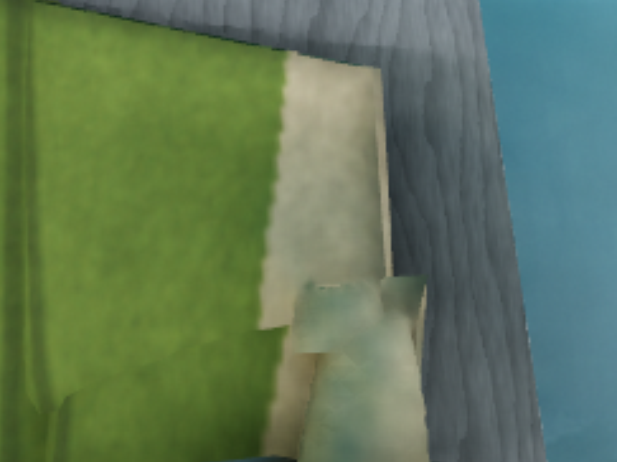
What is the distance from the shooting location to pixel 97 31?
10.6 centimetres

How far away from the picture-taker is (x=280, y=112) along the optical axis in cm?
9.6

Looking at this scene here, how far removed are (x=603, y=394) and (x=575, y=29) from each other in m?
0.144

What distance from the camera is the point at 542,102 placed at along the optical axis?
0.788 ft

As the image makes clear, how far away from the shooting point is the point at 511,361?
0.375 feet

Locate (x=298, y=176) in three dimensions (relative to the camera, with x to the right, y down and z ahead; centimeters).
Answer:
(-0.1, -0.8, 9.2)

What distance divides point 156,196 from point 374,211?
3.2 centimetres

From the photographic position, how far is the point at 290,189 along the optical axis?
0.091 meters

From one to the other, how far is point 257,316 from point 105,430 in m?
0.027

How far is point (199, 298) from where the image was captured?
0.092 meters

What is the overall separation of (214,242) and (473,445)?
5.7 cm

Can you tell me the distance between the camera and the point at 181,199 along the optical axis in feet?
0.316

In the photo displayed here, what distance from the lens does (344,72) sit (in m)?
0.095

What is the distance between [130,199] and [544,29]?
8.08 inches

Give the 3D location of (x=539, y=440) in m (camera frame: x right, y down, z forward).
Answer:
(0.041, 0.036, 0.113)

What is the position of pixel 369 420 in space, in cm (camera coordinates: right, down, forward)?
(0.6, 1.8, 6.4)

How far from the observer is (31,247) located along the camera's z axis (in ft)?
0.337
